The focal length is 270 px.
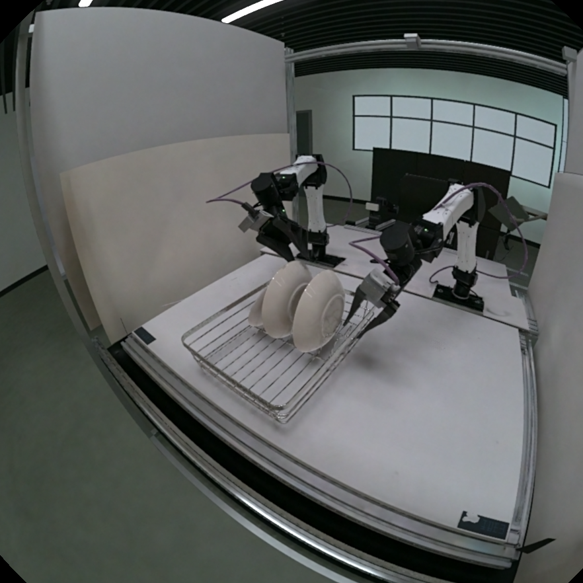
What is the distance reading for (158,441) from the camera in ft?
3.305

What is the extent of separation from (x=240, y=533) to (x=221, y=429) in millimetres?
750

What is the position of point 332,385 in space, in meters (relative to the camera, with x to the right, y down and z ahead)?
(0.092, 0.214, 0.585)

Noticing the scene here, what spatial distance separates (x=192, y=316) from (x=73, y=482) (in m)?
1.261

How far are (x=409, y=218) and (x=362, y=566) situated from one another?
2091 millimetres

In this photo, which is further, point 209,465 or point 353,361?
point 353,361

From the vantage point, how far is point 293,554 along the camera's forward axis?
610 mm

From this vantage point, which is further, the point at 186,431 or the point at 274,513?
the point at 186,431

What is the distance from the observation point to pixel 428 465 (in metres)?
0.388

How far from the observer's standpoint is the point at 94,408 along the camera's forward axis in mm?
1303

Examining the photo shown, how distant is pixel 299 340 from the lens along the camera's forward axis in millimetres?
576

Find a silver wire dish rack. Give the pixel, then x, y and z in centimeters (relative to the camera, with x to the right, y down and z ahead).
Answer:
(195, 328), at (-22.7, 8.7, 60.9)

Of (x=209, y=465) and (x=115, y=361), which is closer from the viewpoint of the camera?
(x=209, y=465)

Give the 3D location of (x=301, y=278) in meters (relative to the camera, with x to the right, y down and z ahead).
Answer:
(0.024, -0.031, 0.642)

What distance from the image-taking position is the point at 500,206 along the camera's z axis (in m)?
0.853

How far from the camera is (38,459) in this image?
88.7 cm

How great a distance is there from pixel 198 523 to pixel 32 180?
1.384 m

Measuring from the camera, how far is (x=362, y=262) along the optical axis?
1129 millimetres
